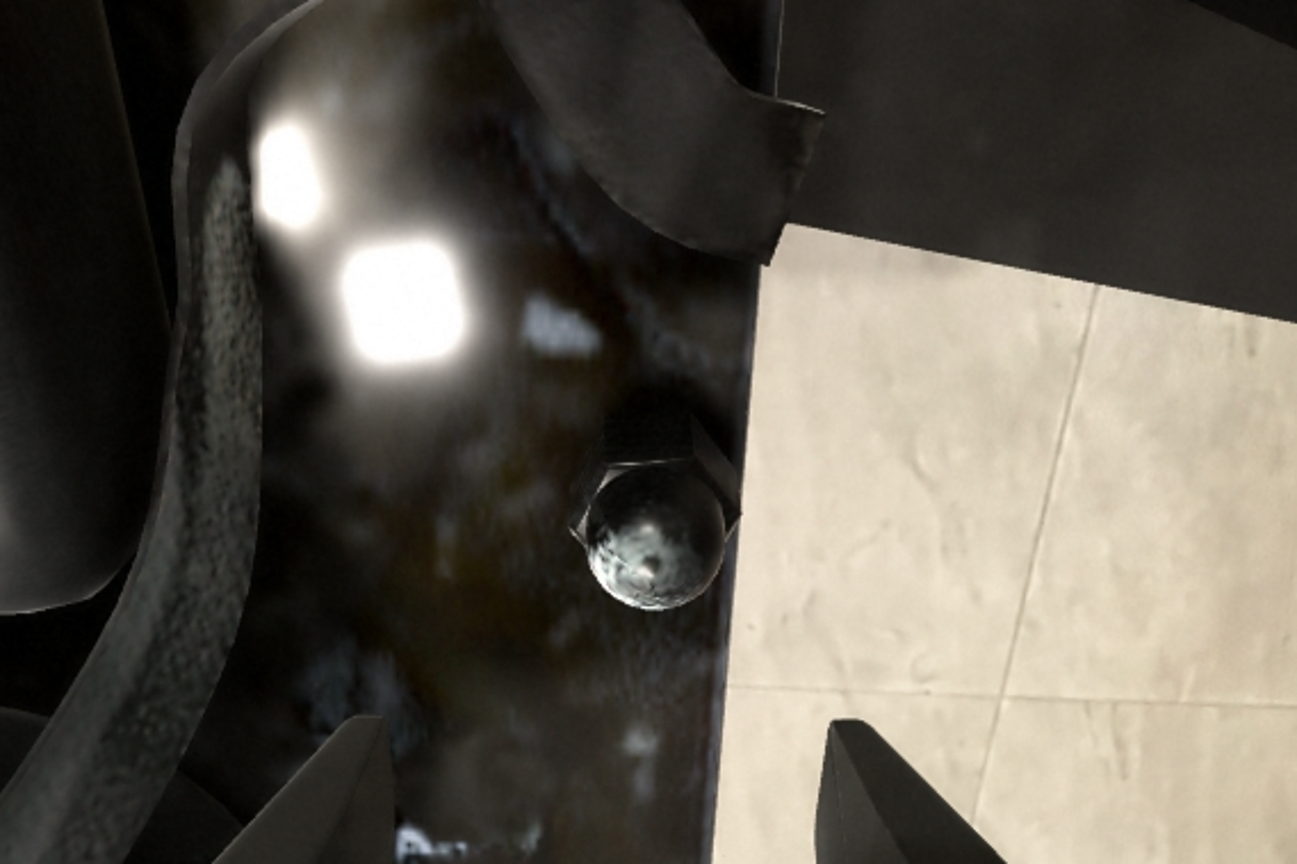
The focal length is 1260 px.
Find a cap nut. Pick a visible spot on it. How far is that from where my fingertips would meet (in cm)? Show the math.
Where the fingertips would meet: at (607, 772), depth ≈ 10.8 cm
Cap nut: at (671, 477), depth ≈ 14.4 cm
Ahead = object depth - fingertip depth = 14.4 - 10.8 = 3.6 cm
Right of the fingertips ≈ 0.7 cm
Down from the fingertips ≈ -2.3 cm
Total distance = sqrt(ahead^2 + right^2 + down^2) = sqrt(3.6^2 + 0.7^2 + (-2.3)^2) = 4.3 cm
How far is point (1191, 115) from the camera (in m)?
0.947
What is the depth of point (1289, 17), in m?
0.692
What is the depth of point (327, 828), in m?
0.083
